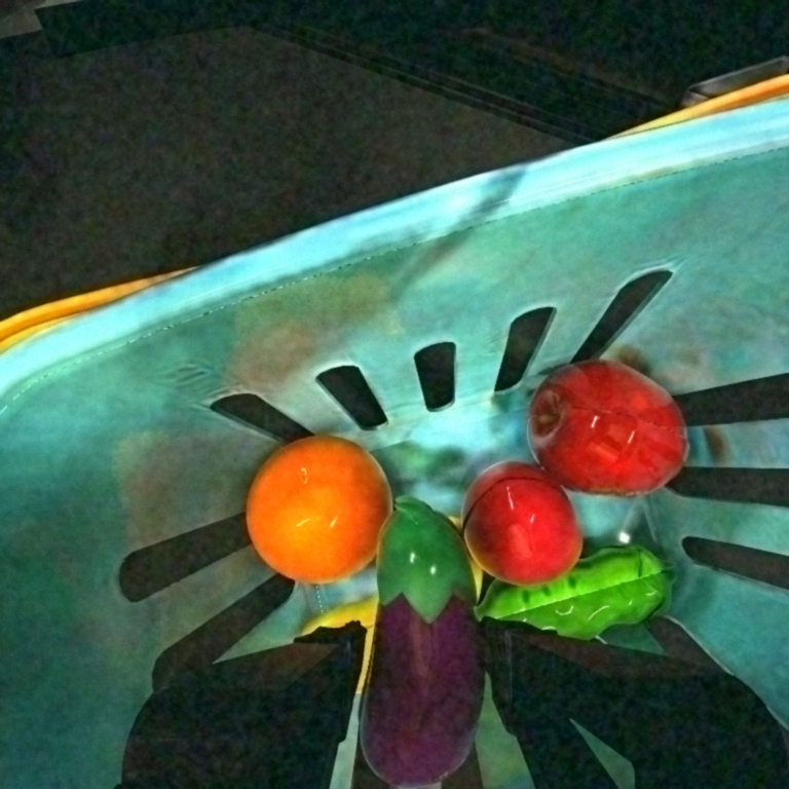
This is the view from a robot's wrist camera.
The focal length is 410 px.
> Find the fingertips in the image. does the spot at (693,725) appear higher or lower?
lower
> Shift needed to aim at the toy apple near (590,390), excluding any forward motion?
0.063m to the right; 0.077m up
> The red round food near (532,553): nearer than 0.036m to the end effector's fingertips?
no
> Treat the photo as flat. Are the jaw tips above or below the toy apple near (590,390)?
below
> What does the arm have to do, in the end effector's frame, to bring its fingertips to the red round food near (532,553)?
0.042m to the right; 0.019m up; 0.018m forward
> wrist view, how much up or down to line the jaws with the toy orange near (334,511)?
0.034m up
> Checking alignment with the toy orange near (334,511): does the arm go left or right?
left
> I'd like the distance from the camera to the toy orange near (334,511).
0.145m
